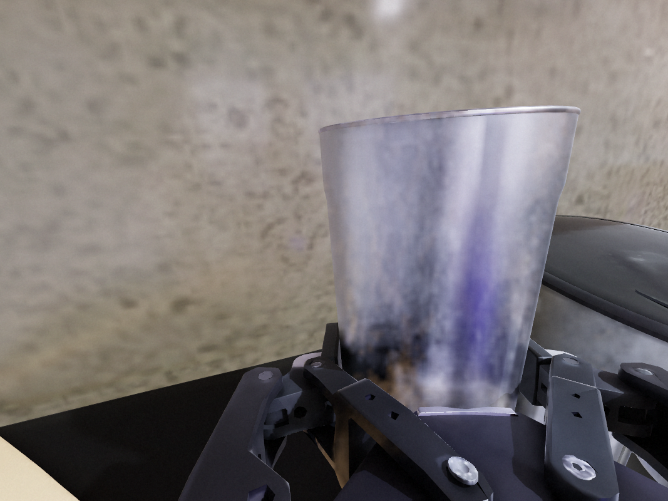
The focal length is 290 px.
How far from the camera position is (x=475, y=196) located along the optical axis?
0.070 meters

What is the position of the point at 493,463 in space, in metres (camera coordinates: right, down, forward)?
(0.038, 0.050, 0.067)

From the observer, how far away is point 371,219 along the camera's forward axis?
8.3 cm

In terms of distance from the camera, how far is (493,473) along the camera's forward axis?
0.064 m

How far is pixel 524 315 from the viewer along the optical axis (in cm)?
8.8

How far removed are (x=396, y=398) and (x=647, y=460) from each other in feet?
0.266

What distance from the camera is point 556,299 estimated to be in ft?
0.533

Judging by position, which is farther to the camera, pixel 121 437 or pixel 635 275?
pixel 121 437

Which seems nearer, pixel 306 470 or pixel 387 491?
pixel 387 491

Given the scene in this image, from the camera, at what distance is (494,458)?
68 mm

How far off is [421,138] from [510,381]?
0.087 metres

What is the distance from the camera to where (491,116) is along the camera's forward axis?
64 millimetres

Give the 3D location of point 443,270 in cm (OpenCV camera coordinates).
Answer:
(3.0, 0.5, 7.8)

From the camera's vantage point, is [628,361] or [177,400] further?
[177,400]

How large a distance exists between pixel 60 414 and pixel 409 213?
297 mm

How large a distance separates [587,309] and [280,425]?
0.162 meters

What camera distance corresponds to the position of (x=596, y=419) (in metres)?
0.071
